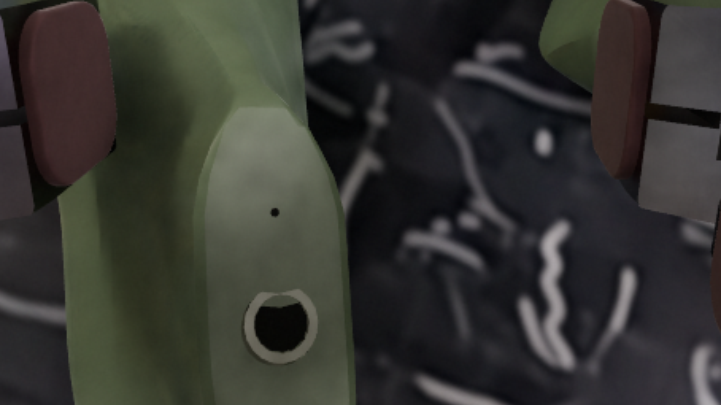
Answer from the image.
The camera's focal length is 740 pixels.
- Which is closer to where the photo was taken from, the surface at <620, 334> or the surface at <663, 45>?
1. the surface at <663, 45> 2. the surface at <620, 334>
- 1
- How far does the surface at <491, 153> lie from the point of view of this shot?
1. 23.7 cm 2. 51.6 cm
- 1
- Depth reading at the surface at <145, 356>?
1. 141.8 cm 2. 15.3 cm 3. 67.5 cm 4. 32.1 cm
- 2
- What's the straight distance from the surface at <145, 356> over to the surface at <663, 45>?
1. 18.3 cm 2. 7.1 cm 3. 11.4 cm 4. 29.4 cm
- 3
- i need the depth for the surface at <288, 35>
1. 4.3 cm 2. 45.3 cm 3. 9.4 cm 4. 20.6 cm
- 4
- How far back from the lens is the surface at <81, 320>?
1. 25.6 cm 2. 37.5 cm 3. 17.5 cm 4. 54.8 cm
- 3
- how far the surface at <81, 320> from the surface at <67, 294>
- 1.2 cm
